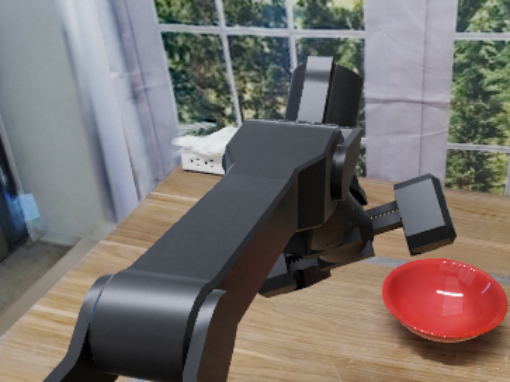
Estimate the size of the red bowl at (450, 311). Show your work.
True size: about 16.1 cm
Edge pixels: (383, 300), (506, 300)
Apparent size = 506 - 383 = 123 px
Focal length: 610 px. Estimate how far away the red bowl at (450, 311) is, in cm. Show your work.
Depth = focal length * true size / apparent size = 610 * 16.1 / 123 = 79.8 cm
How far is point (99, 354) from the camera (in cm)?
21.8
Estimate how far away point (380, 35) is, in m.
1.045
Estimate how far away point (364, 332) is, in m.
0.836
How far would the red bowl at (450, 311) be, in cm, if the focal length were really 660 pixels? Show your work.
Depth = focal length * true size / apparent size = 660 * 16.1 / 123 = 86.4 cm
